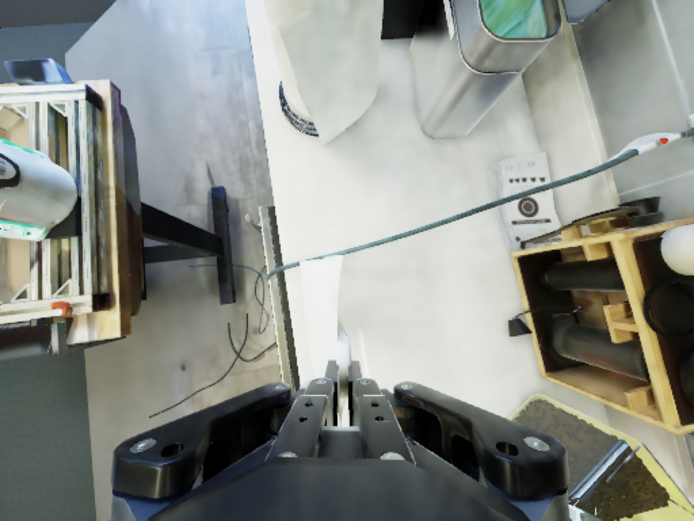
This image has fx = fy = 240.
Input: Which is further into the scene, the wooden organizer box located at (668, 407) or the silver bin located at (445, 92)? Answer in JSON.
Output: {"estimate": "silver bin"}
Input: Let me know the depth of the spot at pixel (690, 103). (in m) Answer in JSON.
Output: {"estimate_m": 0.332}
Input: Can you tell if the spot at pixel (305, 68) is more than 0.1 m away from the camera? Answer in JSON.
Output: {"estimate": true}
